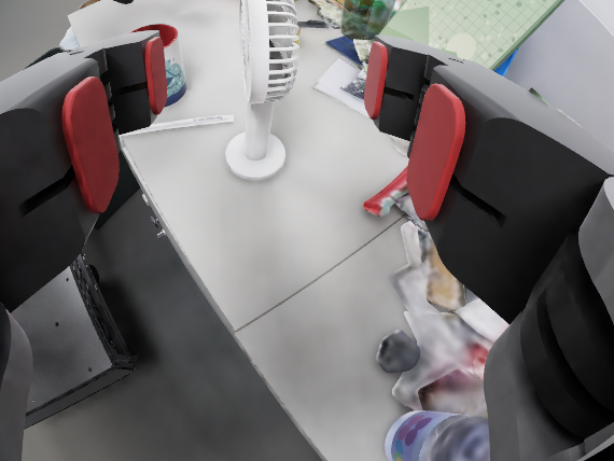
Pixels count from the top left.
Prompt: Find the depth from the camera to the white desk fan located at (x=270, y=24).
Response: 19 centimeters.

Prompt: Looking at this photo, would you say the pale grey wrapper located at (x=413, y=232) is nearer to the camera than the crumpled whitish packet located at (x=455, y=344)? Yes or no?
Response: No.

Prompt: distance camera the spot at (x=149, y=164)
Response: 36 centimeters.

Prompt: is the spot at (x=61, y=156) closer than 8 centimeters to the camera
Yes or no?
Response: Yes.

